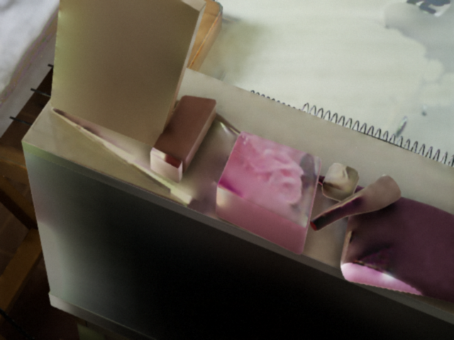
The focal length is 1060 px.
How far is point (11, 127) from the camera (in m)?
2.07
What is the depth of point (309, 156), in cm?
80.7
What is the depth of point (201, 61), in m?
1.24
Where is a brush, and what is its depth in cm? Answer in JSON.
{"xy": [377, 197], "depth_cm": 78.2}
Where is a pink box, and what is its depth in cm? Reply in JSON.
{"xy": [280, 178], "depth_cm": 79.5}
